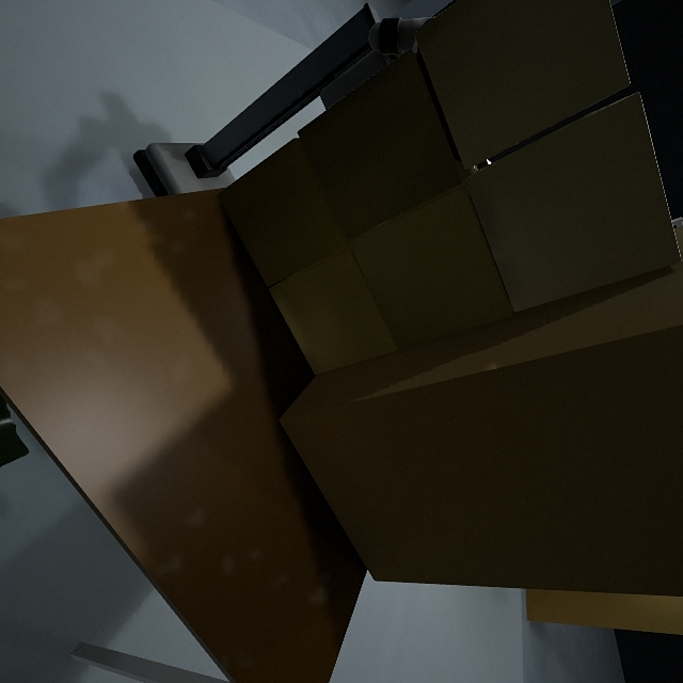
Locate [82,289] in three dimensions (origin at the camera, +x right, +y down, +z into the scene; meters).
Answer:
(-0.400, -0.080, 0.584)

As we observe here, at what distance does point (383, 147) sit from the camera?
0.726 meters

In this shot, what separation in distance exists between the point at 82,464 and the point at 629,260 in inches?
35.84

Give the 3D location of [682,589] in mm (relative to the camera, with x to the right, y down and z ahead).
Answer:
(591, 430, 655)

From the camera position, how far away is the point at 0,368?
475 millimetres

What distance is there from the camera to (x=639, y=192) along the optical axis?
60.3cm

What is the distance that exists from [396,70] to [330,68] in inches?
39.30

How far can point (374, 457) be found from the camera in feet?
2.602

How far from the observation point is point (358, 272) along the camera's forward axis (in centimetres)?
84.4

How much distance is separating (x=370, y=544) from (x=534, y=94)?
3.199 ft

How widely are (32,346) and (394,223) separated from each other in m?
0.635

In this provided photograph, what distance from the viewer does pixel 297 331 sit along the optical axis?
97.7 cm

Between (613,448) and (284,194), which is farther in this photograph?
(284,194)

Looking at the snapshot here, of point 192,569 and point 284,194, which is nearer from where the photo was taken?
point 192,569

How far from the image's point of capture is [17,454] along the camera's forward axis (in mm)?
1014

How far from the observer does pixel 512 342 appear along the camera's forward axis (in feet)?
2.186

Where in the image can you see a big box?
(347,320)

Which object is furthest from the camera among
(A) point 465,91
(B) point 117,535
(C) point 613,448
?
(A) point 465,91
